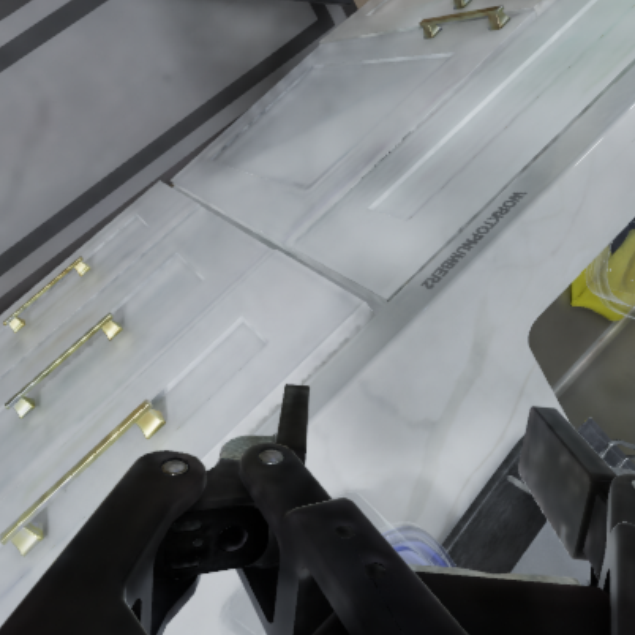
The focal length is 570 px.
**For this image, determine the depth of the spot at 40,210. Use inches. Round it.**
Approx. 43 in

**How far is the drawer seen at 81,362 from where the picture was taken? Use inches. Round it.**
Approx. 27 in

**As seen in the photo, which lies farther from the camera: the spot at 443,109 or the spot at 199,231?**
The spot at 199,231

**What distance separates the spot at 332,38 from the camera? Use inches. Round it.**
Approx. 42 in

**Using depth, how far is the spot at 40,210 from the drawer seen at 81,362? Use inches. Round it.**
Approx. 21 in

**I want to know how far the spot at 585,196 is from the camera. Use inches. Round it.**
Approx. 17 in

